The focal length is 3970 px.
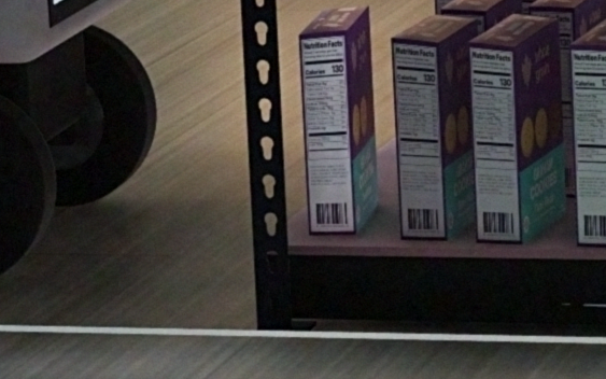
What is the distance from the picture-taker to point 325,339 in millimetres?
3691

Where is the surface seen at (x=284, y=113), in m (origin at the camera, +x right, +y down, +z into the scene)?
(-0.022, -0.092, 4.802)

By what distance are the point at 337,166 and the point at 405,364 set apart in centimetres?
22.4

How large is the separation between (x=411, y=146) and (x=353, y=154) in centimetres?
6.7

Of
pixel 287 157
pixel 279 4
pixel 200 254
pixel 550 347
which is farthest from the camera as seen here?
pixel 279 4

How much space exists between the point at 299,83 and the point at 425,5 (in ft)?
1.917

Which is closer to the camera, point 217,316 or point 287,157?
point 217,316

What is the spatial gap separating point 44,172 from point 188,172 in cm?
55.8

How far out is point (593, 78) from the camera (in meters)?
3.585

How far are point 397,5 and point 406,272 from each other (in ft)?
6.285

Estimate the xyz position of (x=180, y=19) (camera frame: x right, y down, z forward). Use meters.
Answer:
(-0.170, -0.235, 5.523)

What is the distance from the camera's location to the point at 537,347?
3.623 metres

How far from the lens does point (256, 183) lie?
368.4 cm

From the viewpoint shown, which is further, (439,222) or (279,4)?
(279,4)

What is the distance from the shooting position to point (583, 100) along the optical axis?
11.788 ft

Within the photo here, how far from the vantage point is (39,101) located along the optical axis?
4.064 meters

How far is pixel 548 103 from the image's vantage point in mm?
3705

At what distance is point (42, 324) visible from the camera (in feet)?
12.485

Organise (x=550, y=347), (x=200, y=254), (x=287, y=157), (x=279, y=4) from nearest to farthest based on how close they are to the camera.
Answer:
1. (x=550, y=347)
2. (x=200, y=254)
3. (x=287, y=157)
4. (x=279, y=4)

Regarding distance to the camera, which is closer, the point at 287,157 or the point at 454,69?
the point at 454,69

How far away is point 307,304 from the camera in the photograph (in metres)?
3.699

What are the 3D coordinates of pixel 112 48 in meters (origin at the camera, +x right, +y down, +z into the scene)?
(-0.205, -0.151, 4.277)

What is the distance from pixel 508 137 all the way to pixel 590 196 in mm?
93
